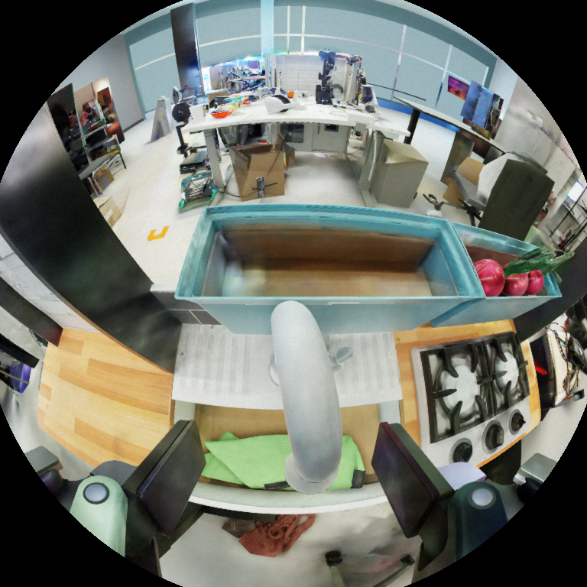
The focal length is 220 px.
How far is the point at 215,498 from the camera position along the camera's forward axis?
189 mm

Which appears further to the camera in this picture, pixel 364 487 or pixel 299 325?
pixel 364 487

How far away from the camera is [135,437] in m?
0.21

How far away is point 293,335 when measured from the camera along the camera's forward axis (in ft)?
0.25

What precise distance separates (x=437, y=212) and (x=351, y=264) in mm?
1662

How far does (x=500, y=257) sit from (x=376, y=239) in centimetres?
22.4

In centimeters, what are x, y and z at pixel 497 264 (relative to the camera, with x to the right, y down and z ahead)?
(23.2, -3.3, 16.7)

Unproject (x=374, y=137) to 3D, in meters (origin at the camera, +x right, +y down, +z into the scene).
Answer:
(0.500, -0.970, 1.031)

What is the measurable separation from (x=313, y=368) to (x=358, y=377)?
23.6 centimetres

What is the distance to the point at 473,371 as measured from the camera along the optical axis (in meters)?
0.23

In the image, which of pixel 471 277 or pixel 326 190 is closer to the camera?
pixel 471 277

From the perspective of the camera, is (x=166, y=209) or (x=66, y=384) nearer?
(x=66, y=384)

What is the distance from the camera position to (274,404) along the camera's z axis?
0.821ft

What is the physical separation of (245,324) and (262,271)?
5.7 cm

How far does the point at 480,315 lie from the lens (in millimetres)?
214

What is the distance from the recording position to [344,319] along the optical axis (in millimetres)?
197

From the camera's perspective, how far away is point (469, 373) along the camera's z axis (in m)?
0.24
